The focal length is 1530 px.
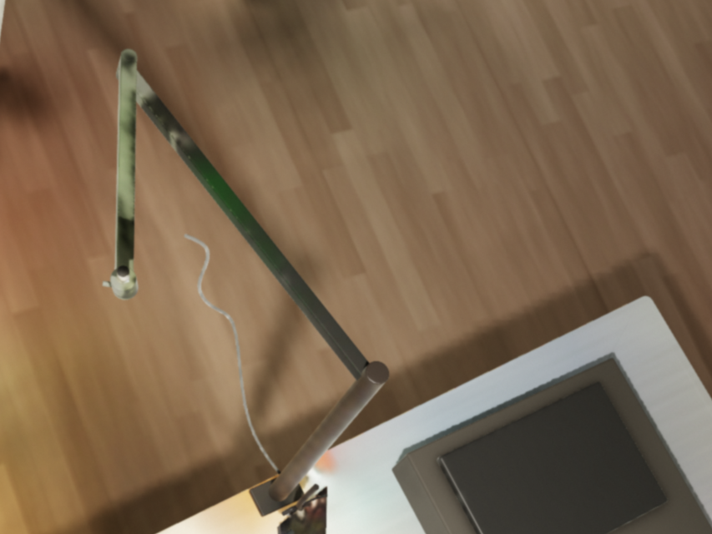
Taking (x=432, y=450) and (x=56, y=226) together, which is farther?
(x=56, y=226)

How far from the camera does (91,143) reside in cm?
364.9

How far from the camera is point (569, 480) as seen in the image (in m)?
2.54

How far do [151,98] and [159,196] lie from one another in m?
1.56

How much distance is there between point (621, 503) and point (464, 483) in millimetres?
278

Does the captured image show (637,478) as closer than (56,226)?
Yes

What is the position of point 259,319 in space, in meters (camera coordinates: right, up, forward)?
(-0.226, -0.122, 3.577)

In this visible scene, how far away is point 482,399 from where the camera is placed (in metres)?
2.69

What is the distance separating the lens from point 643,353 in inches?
110.87

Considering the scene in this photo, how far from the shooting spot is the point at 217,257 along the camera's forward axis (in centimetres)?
361.5

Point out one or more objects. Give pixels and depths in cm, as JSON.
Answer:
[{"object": "dark grey rectangular panel", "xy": [504, 486], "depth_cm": 250.5}]

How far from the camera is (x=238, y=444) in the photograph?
3433 mm

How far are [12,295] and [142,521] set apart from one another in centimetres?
58.9

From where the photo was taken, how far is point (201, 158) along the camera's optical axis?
2.08m

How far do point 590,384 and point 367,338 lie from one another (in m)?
1.06

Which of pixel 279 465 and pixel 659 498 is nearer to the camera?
pixel 659 498

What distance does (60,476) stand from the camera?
3.29 meters

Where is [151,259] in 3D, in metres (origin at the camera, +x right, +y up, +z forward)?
(-0.475, 0.018, 3.565)
